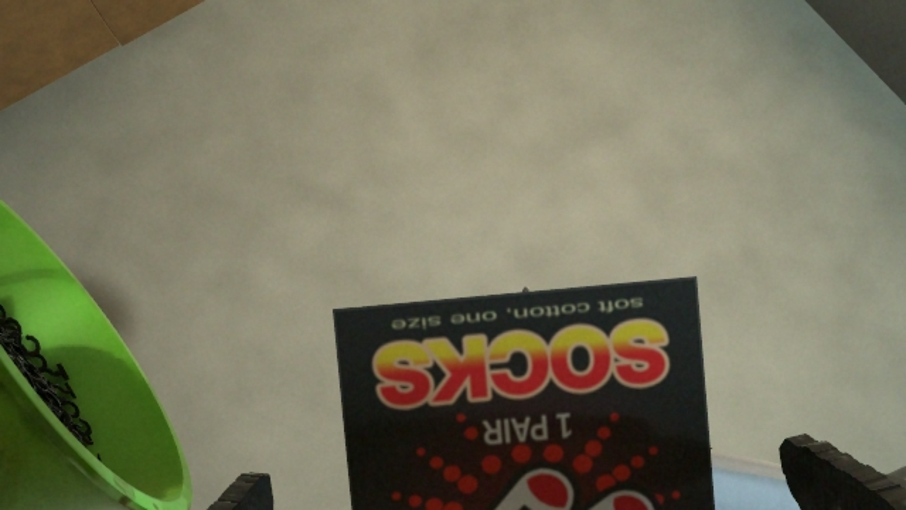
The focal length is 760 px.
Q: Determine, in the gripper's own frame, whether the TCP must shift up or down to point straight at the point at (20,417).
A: Down.
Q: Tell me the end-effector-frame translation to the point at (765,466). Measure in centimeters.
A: Right: 17 cm, down: 12 cm, forward: 30 cm.
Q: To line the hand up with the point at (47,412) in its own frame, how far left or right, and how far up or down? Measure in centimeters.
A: Left: 26 cm, down: 10 cm.
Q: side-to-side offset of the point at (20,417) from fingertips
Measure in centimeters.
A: Left: 28 cm.
